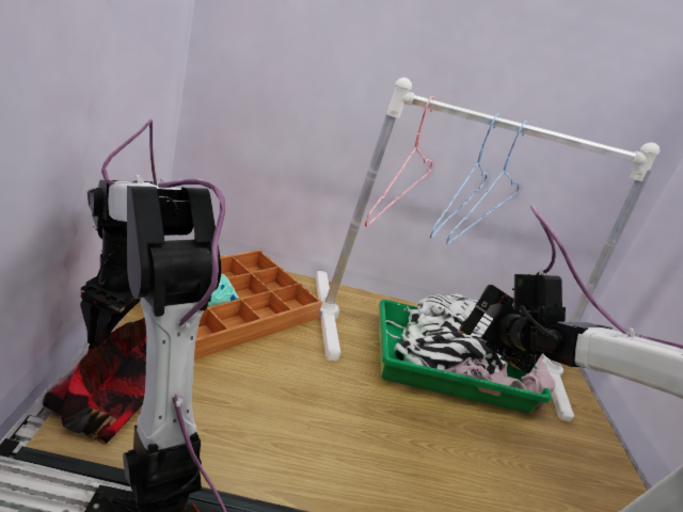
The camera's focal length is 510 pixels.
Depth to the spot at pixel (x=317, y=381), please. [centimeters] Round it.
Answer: 104
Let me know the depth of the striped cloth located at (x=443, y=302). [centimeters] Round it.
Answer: 124
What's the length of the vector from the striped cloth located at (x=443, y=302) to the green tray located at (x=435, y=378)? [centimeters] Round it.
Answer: 22
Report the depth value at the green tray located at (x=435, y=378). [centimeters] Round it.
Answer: 108
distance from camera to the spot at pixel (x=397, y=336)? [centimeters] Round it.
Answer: 125
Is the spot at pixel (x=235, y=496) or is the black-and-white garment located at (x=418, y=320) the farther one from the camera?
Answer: black-and-white garment located at (x=418, y=320)
